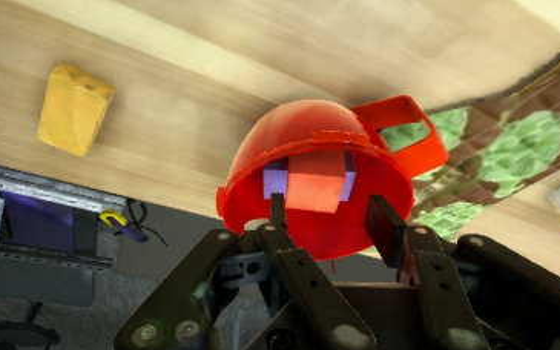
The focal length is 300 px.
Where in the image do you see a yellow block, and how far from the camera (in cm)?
(82, 109), 21.6 cm

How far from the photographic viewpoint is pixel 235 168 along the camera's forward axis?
202 mm

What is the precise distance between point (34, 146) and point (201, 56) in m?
0.190

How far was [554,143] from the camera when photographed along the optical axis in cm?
26.9

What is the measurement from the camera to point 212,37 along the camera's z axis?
202 millimetres

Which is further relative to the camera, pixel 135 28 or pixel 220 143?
pixel 220 143

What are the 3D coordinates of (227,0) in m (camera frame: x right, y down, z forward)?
(-0.034, -0.111, 0.186)

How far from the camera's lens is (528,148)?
0.270 meters

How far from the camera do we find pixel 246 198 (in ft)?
0.882

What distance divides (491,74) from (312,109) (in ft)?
0.474

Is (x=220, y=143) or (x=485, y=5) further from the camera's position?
(x=220, y=143)

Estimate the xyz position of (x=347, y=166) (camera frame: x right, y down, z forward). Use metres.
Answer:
(0.054, -0.007, 0.247)

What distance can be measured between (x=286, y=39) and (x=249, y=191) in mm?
133

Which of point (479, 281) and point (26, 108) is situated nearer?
point (479, 281)

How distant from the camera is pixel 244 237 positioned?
0.124 m

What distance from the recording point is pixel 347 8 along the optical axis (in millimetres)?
194

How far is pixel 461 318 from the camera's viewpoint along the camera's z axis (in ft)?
0.249

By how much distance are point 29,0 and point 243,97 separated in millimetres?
150
